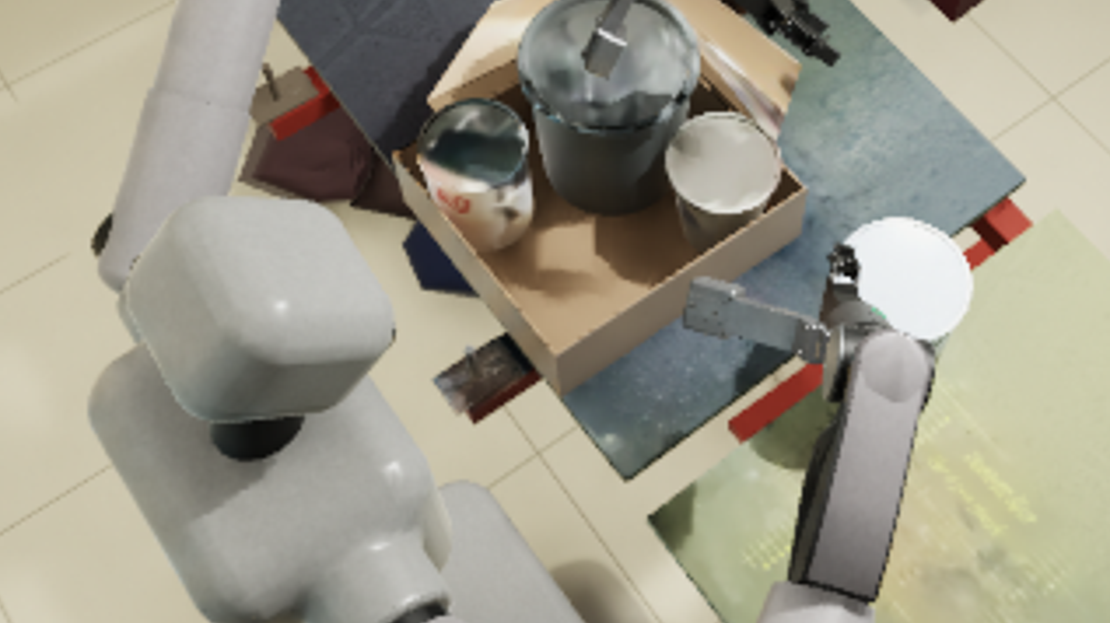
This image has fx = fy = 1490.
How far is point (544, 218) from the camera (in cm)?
171.0
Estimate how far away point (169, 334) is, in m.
1.013
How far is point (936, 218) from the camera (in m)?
1.740
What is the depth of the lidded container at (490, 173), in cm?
156.4
